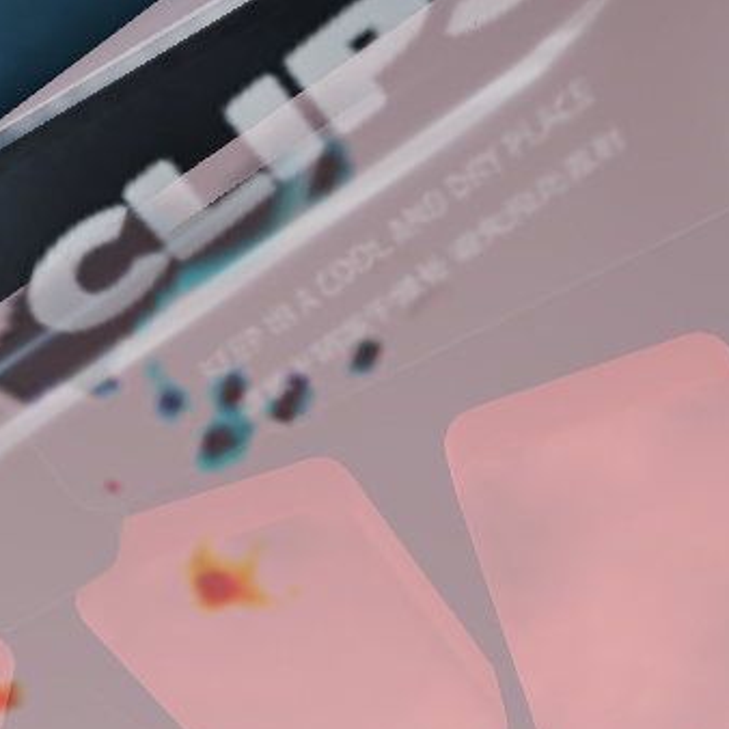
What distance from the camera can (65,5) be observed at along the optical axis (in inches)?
4.55

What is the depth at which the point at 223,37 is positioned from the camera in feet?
0.346

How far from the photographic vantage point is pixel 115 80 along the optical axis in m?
0.107

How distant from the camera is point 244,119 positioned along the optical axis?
0.107 metres
